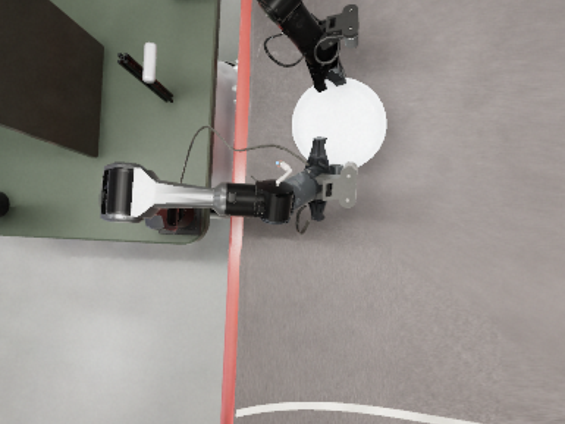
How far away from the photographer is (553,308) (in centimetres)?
113.4

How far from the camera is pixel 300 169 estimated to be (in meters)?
1.214

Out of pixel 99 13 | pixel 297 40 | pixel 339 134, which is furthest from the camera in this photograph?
pixel 99 13

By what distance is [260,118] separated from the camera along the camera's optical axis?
1232 mm

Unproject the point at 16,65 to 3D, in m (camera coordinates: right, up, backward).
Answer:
(-0.501, 0.276, -0.984)

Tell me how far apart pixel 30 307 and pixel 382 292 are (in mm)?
1577

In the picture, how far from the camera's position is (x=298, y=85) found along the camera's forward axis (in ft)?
4.025

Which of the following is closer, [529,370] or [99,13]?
[529,370]

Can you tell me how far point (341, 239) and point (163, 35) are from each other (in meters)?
0.689

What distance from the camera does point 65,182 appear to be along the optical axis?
4.406ft

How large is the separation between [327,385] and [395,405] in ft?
0.508

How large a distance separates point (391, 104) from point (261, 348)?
24.86 inches

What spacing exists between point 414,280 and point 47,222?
929 millimetres

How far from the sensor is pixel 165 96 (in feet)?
4.158

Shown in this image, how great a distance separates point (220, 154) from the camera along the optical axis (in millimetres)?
1692

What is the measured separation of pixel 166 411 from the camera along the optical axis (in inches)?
79.43

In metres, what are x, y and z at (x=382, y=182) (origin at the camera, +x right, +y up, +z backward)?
(0.227, 0.066, -1.191)

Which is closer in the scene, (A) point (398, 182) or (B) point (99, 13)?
(A) point (398, 182)

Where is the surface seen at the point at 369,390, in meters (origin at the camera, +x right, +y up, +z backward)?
(0.195, -0.402, -1.164)

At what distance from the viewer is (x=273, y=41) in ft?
4.069

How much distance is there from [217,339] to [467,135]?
4.130ft

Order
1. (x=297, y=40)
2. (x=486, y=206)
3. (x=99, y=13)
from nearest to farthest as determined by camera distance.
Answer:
(x=297, y=40) → (x=486, y=206) → (x=99, y=13)
